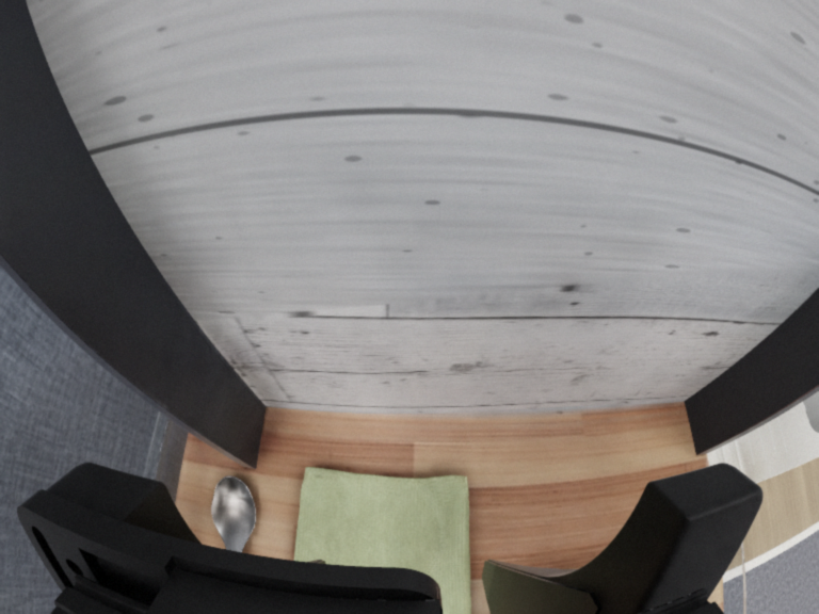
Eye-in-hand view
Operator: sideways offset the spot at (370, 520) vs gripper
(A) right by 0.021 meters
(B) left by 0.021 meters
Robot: (B)
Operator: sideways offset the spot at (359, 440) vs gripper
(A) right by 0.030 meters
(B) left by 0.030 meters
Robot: (B)
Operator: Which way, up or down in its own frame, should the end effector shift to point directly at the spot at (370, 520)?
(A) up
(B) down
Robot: (B)
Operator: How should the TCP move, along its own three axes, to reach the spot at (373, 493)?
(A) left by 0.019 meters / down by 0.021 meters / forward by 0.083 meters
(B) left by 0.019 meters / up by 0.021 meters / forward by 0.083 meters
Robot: (A)
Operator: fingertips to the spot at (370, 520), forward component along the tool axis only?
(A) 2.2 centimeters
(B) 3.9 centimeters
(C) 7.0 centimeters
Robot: (C)
